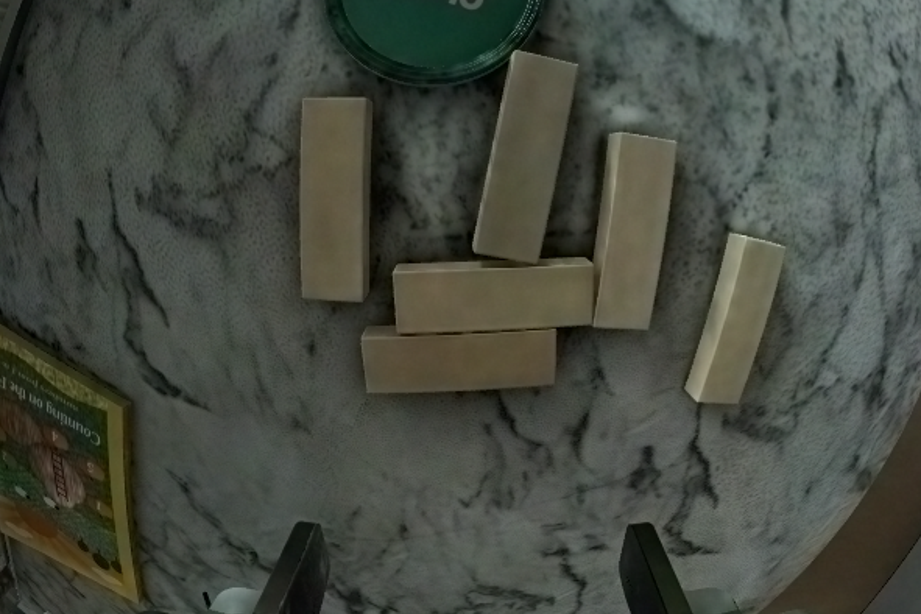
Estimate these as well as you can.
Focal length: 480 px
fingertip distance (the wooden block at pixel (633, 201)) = 0.12 metres
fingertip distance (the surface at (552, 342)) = 0.08 metres
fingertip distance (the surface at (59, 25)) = 0.29 metres
